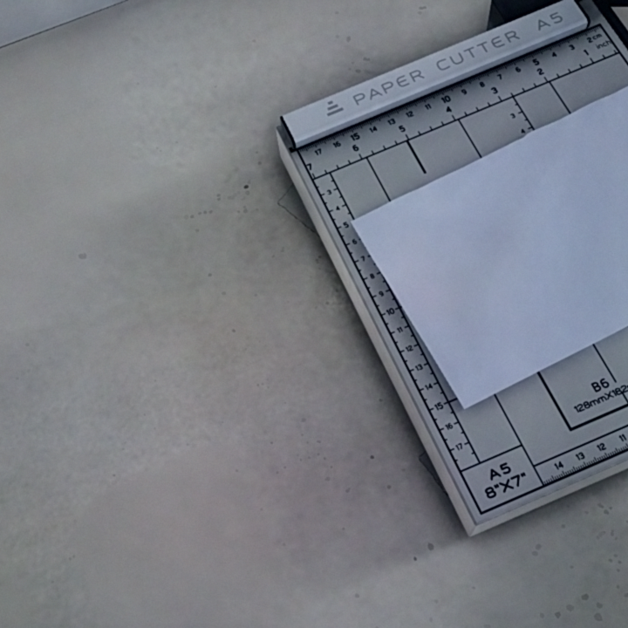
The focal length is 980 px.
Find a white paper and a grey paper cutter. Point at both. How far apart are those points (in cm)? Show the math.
White paper: at (542, 258), depth ~ 45.1 cm
Grey paper cutter: at (411, 114), depth ~ 49.1 cm
Offset across the image ~ 9.2 cm
Depth offset = 49.1 - 45.1 = 4.0 cm
Straight-line distance = sqrt(offset across the image**2 + depth offset**2) = sqrt(9.2**2 + 4.0**2) = 10.0 cm
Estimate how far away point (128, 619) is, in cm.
44.8
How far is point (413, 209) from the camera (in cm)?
46.7
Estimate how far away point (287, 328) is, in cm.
49.3
